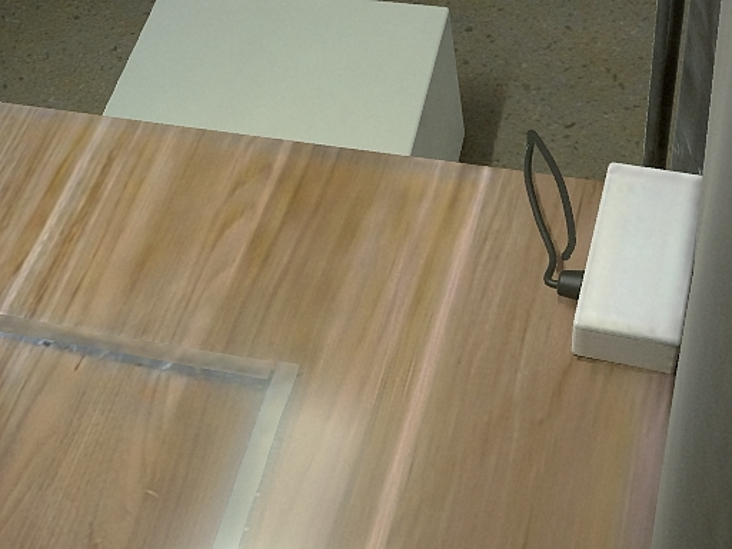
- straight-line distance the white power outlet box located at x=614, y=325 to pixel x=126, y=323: 14 inches
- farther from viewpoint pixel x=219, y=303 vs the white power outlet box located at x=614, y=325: pixel x=219, y=303
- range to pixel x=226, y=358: 31 inches
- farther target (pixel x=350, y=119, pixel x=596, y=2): pixel x=596, y=2
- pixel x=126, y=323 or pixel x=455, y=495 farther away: pixel x=126, y=323
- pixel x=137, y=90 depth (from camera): 69 inches
